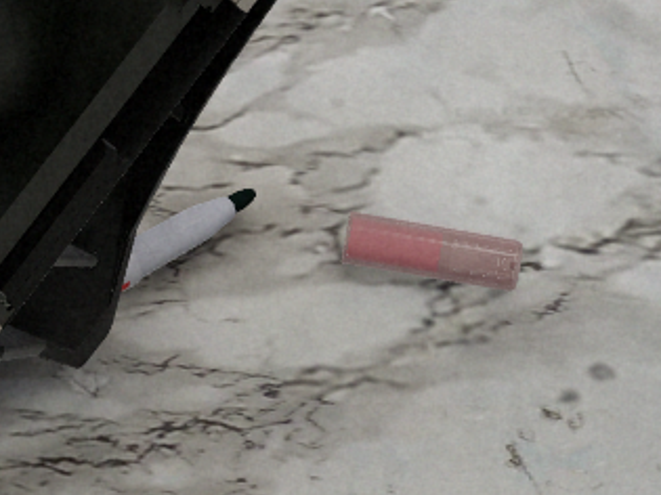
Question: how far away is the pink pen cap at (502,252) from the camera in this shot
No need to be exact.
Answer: 30 inches or so.

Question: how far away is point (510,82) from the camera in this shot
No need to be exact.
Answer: 33 inches or so.

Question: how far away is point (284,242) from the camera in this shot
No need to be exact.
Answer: 31 inches or so.

